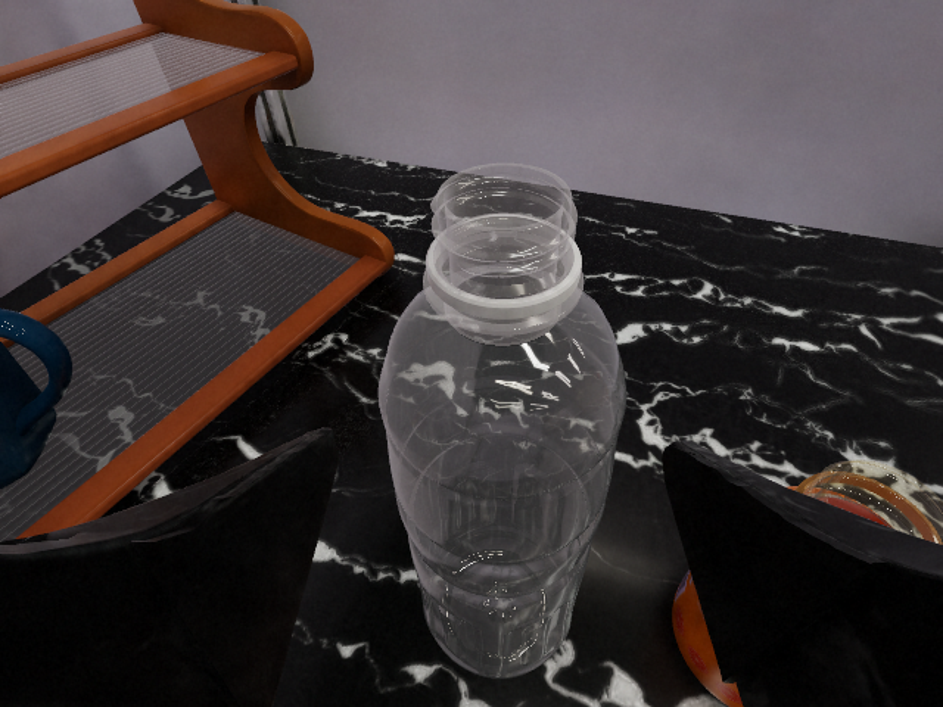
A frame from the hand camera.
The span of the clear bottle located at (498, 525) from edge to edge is 0.05 metres.
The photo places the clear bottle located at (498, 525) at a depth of 0.12 metres.
